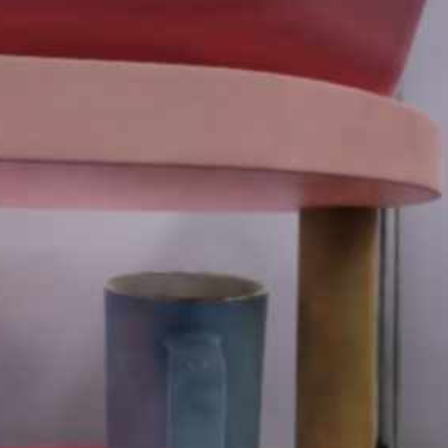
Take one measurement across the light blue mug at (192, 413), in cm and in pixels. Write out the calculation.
Actual size ≈ 7.1 cm
Edge pixels: (105, 413), (261, 413)
Size in the image = 261 - 105 = 156 px
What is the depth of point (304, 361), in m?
0.137
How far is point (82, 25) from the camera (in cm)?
5.5
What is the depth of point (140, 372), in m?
0.144
